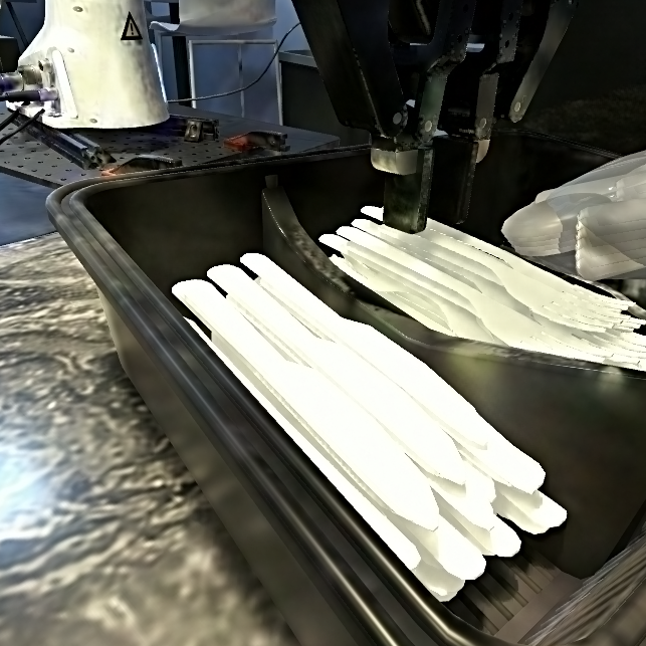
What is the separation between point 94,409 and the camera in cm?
21.7

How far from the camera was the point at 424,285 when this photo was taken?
0.709 ft

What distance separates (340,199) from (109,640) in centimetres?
22.1

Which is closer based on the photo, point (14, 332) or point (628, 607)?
point (628, 607)

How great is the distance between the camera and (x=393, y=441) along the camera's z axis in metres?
0.149

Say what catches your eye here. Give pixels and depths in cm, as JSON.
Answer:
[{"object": "disposable fork", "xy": [521, 334], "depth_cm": 18.5}]

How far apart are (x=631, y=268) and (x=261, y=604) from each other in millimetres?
189

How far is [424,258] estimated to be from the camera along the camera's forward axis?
25.0cm

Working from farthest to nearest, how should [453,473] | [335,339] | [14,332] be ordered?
1. [14,332]
2. [335,339]
3. [453,473]

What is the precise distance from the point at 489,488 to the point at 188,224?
0.559ft

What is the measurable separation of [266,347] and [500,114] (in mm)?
146

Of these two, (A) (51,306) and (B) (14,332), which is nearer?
(B) (14,332)

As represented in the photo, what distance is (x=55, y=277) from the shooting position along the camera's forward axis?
1.008 feet

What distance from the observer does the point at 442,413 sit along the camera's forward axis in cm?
16.0

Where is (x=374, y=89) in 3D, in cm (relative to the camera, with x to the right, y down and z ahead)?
(1.8, -7.9, 17.7)

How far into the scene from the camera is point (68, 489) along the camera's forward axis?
18.2 centimetres

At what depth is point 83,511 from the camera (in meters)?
0.175

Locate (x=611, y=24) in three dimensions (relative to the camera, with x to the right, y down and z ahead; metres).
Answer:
(0.266, -0.275, 0.475)
